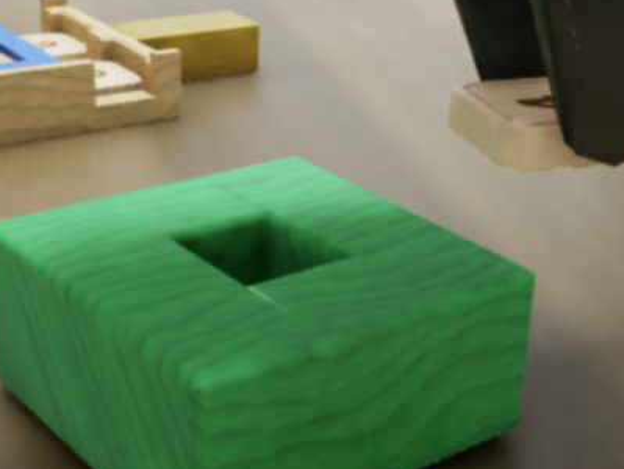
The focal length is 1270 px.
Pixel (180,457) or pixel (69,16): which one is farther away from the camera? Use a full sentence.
Comparing how far pixel (180,457) and pixel (69,16) are from the camera, the farther is pixel (69,16).
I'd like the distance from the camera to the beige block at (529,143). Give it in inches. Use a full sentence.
The distance from the camera to the beige block at (529,143) is 8.3 inches.
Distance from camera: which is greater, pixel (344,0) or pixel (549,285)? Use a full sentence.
For pixel (344,0) versus pixel (549,285), the deeper object is pixel (344,0).
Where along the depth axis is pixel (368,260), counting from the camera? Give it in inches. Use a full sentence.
The camera depth at pixel (368,260) is 9.3 inches.
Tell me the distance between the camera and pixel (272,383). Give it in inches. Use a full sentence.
Looking through the camera, pixel (272,383) is about 7.9 inches away.
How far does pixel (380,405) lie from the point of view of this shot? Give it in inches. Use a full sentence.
Pixel (380,405) has a depth from the camera of 8.6 inches.
